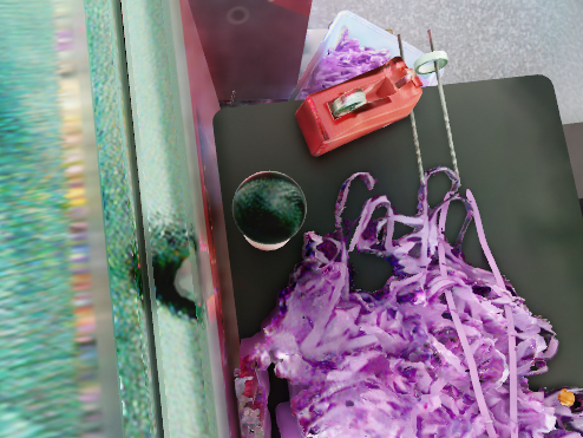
[INFO] depth reading for the point at (x=162, y=302): 0.285m
[INFO] 3D distance between the translucent plastic bin at (x=385, y=40) and the pale tape roll at (x=427, y=57): 0.451m
[INFO] depth separation the pale tape roll at (x=427, y=57) to the translucent plastic bin at (x=385, y=40): 0.392m
[INFO] straight-line distance the red tape dispenser at (x=390, y=108) to the point at (x=120, y=320): 0.369m
[INFO] sensor-to-red tape dispenser at (x=390, y=108) distance: 0.437m
